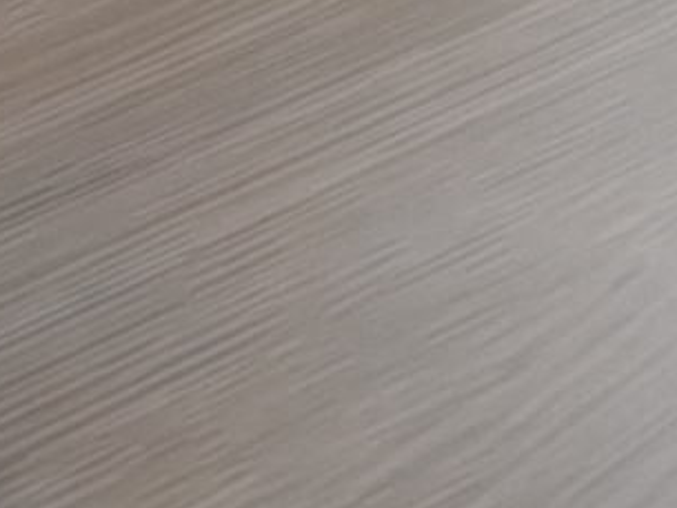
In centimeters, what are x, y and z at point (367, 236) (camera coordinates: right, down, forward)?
(0.5, -0.3, 25.0)

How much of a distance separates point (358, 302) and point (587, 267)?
0.140ft

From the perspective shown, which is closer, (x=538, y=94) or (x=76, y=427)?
(x=76, y=427)

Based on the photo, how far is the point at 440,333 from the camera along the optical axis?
242 millimetres

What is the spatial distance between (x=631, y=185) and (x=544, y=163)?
0.02 metres

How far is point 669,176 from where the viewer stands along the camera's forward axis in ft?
0.84

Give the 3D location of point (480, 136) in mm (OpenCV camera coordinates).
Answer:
(27, -22, 260)

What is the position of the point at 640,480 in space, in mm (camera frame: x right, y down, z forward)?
(52, 39, 230)

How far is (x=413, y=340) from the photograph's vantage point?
0.24 meters

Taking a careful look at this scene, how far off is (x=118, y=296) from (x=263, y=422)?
0.117 feet

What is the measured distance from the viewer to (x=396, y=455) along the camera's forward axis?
0.23 metres

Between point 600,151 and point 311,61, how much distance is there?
59 millimetres

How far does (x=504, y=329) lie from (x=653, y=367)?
0.03m

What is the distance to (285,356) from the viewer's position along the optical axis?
23.9cm

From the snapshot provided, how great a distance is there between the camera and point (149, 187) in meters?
0.25

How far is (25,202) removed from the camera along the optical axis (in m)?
0.25

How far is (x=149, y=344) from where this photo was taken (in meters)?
0.24

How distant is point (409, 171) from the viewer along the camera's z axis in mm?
256

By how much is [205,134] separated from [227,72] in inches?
0.58
